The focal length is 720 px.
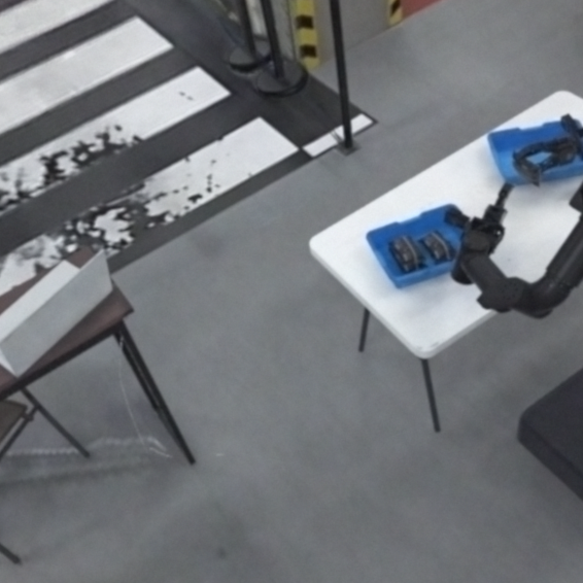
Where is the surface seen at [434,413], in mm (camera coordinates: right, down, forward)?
(529, 454, 2702)

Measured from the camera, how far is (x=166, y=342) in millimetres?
3243

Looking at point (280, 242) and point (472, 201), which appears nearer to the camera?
point (472, 201)

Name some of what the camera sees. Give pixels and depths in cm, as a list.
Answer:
- black packet [402, 249]: 230.8 cm
- laptop [91, 283]: 203.2 cm

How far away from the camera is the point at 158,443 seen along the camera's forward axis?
9.556 feet

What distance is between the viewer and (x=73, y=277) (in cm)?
192.6

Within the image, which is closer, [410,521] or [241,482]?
[410,521]

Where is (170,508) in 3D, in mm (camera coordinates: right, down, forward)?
(-463, 828, 2723)

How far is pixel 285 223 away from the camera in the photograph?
3631 millimetres

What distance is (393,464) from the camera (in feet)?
8.947

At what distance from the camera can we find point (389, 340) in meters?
3.092

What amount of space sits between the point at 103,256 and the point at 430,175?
1227mm

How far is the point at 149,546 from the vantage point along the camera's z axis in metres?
2.636

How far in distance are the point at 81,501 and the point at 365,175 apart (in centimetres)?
210.8

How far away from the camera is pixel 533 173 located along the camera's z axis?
2222 mm

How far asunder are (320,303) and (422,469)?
0.908 metres

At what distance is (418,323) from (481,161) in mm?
759

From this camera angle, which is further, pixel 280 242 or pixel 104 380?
pixel 280 242
